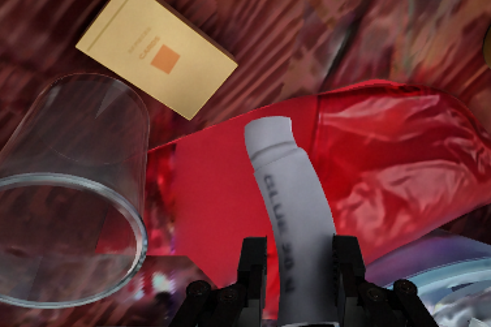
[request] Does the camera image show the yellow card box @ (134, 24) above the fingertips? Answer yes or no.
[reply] yes
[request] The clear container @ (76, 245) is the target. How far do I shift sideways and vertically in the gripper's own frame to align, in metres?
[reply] left: 0.134 metres, down: 0.066 metres
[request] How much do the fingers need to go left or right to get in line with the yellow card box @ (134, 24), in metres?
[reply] left: 0.100 metres
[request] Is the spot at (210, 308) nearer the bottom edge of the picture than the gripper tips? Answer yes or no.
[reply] yes
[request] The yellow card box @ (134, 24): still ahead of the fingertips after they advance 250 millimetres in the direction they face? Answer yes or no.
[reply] no
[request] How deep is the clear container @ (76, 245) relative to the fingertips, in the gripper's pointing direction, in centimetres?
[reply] 7.9 centimetres
